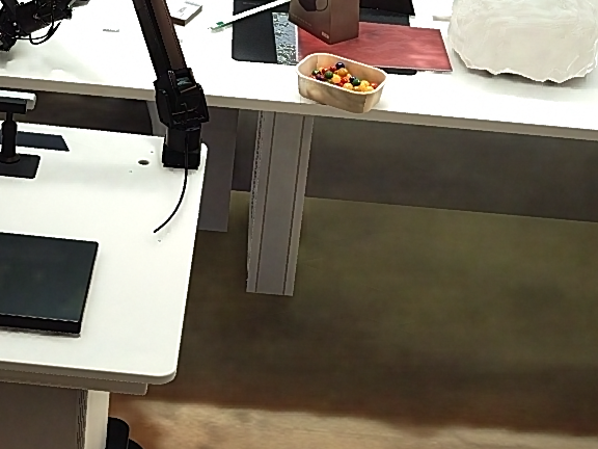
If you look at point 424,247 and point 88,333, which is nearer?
point 88,333

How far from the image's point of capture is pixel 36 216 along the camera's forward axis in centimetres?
355.8

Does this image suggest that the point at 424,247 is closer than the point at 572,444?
No

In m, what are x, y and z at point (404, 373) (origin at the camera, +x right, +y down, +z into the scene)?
(0.229, 0.324, 4.616)

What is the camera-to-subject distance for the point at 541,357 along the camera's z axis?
4728mm

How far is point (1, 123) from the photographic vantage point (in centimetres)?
385.0

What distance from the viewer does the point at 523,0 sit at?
4.171m

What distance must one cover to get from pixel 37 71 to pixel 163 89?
40.3 cm

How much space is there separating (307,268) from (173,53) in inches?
51.13

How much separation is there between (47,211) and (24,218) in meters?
0.047

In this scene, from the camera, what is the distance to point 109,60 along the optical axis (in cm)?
409.5

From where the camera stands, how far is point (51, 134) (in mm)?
3828

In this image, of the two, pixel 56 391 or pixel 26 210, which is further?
pixel 26 210

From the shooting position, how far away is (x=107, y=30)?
4.200m

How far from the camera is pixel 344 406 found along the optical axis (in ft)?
14.717

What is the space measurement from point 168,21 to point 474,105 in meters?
0.674

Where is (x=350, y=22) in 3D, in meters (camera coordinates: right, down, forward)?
(0.102, -0.403, 4.249)
